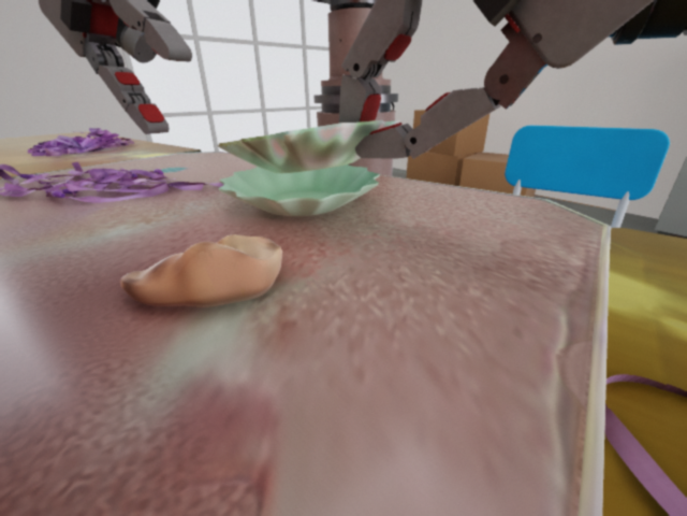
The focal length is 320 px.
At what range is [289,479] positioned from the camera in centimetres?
11.7

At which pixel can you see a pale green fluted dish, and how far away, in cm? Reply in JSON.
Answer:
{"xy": [342, 143], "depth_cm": 29.6}

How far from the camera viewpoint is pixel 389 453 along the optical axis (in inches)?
4.93

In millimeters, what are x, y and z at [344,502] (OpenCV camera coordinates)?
(0, 83, 110)

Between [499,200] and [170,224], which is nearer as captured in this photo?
[170,224]

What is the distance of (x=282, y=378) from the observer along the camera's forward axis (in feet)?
0.521

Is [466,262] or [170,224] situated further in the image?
[170,224]

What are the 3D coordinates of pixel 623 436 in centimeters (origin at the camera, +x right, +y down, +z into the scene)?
(12.8, 8.2, 14.8)

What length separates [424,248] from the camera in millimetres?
288

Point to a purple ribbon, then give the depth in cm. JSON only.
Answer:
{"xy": [150, 192], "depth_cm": 45.0}

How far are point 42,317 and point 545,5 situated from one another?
0.371m

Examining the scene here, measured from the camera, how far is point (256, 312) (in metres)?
0.208

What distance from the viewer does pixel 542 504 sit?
109mm

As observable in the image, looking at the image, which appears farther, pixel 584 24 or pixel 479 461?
pixel 584 24

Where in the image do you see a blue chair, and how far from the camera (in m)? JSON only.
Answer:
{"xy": [614, 159], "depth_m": 0.919}

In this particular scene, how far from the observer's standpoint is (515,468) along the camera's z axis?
12.0cm

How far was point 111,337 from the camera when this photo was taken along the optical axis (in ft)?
0.618

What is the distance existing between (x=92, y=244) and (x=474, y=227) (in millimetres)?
373

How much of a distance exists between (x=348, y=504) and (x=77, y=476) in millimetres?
100

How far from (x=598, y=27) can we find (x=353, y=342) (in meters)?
0.236

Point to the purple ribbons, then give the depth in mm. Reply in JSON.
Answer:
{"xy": [615, 431], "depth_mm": 152}
